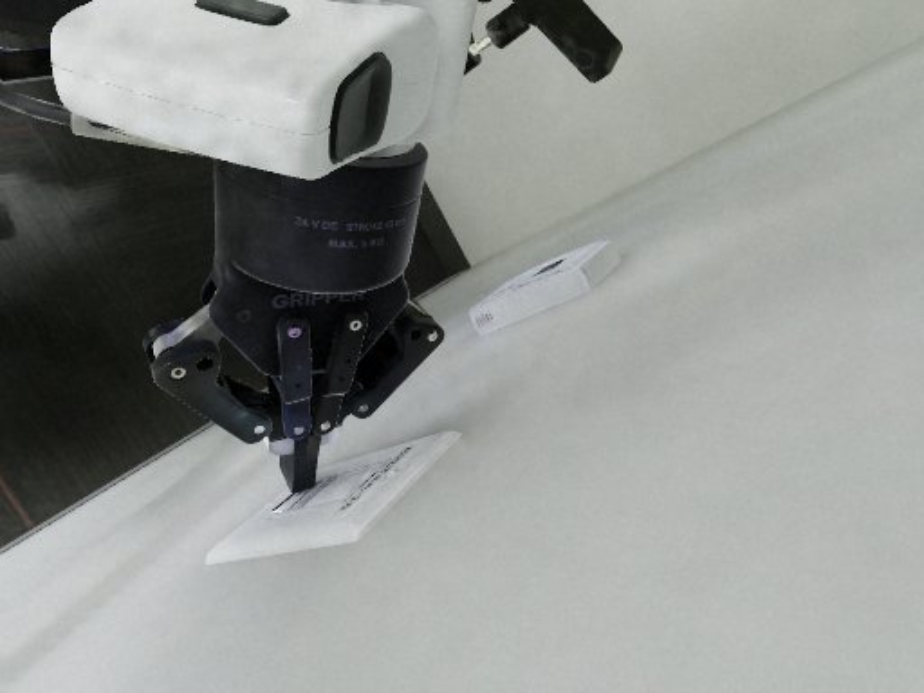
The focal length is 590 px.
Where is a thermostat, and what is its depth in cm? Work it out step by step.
Pixel: (502, 307)
Endpoints: (471, 316), (618, 255)
Size in the image = sqrt((618 - 471)^2 + (316 - 255)^2) = 159 px
Physical size: about 13.5 cm
Distance = focal length * physical size / size in the image = 590 * 13.5 / 159 = 50.1 cm
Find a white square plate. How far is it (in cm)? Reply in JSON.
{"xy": [347, 491], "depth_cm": 25.2}
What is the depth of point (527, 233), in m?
1.948
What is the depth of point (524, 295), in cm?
48.0
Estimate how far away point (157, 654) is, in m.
0.210
